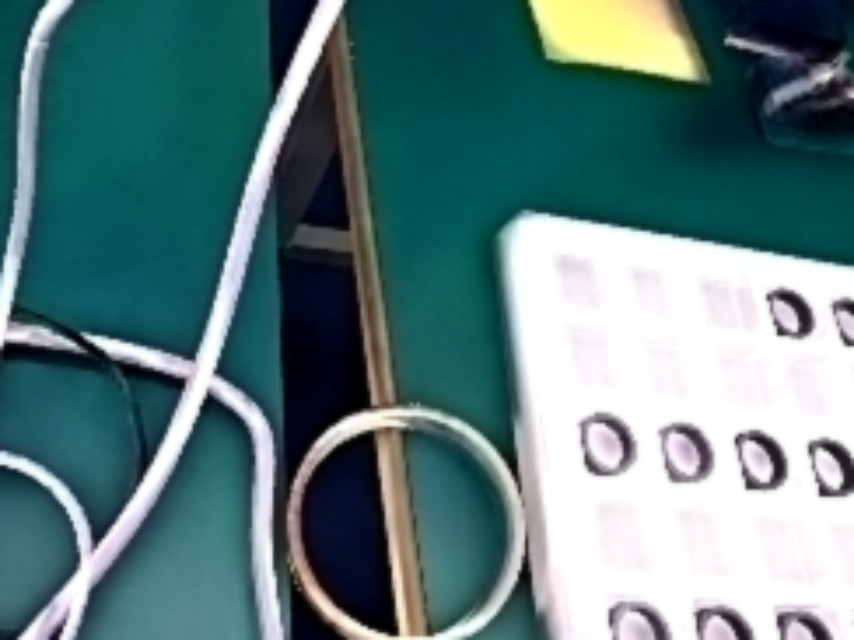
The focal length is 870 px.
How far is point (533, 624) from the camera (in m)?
0.32
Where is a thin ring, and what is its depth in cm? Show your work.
Pixel: (505, 498)
Edges: (287, 528), (524, 528)
Size in pixels = 524 - 287 = 237 px
Physical size ≈ 8.4 cm
Depth = focal length × physical size / size in pixels = 870 × 8.4 / 237 = 30.8 cm
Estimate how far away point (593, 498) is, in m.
0.33
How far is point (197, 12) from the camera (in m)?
0.40
